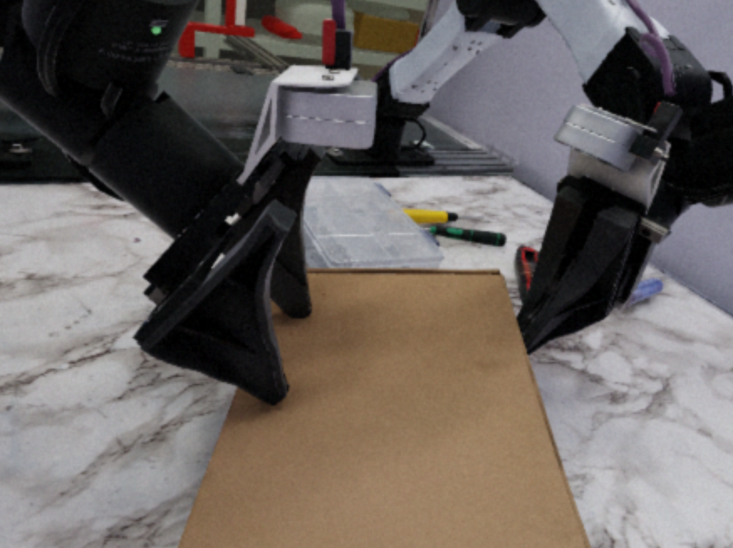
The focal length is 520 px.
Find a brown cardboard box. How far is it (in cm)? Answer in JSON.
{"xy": [388, 413], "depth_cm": 29.7}
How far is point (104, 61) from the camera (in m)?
0.21
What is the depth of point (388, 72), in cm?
79.0
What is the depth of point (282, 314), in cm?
38.2
